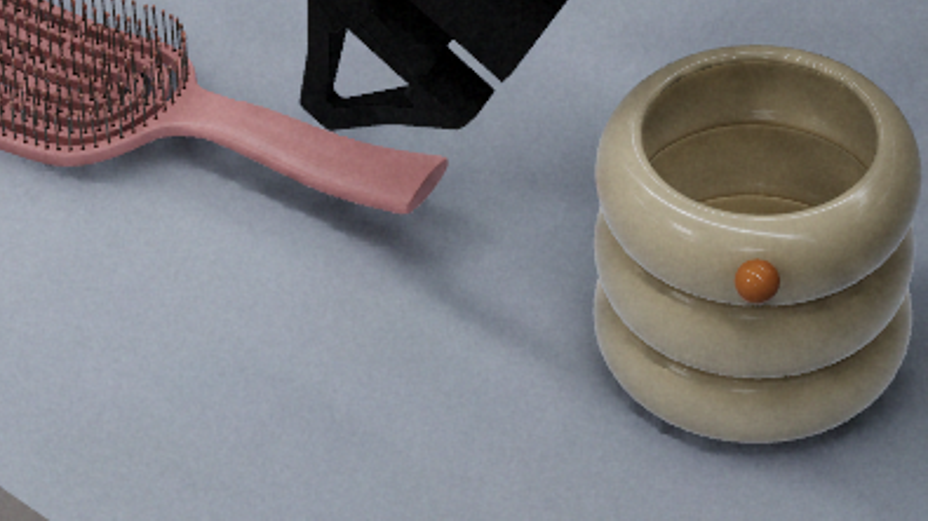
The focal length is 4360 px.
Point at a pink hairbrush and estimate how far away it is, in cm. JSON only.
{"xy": [311, 156], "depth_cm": 151.5}
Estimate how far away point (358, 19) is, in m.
1.392
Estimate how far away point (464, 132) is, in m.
1.554
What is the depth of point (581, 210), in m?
1.520
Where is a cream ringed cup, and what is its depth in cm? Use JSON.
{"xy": [710, 339], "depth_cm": 139.5}
